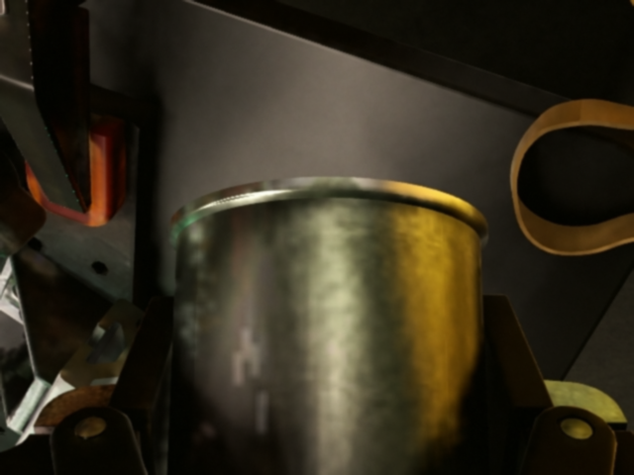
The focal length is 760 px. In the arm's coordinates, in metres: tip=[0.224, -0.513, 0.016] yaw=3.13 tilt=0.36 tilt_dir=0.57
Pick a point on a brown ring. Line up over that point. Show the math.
Brown ring: pixel (527, 222)
Spot straight below the gripper: (398, 163)
Offset right in the picture: about 0.038 m
Offset up in the picture: about -0.007 m
Picture right, in the arm's axes = (cos(yaw), sin(yaw)) = (cos(3.13), sin(3.13)) = (-1.000, 0.012)
Picture up, in the arm's axes = (-sin(yaw), cos(yaw)) = (-0.012, -1.000)
Move = offset right * picture right + offset up * picture up = 0.038 * (-1.000, 0.012) + (-0.007) * (-0.012, -1.000) = (-0.038, 0.007) m
New position = tip + move = (0.224, -0.513) + (-0.038, 0.007) = (0.186, -0.506) m
Distance to move = sqrt((-0.038)^2 + 0.007^2) = 0.039 m
Lined up to begin with (within 0.02 m)? 0.039 >= 0.02, so no
